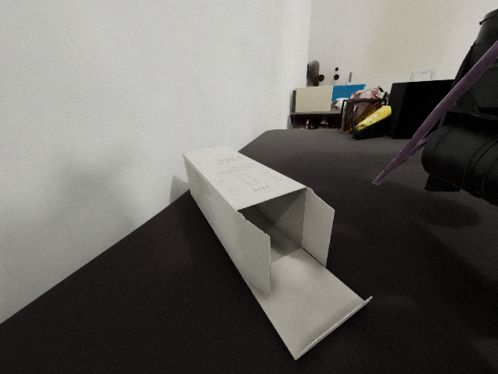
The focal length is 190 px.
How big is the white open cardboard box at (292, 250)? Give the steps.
True span ≈ 21.4 cm
Opposite edges: (228, 147), (339, 325)
Span in pixels = √((339 − 228)² + (325 − 147)²) = 210 px
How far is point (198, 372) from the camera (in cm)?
10.9
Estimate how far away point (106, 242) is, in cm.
21.9
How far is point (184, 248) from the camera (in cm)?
19.9
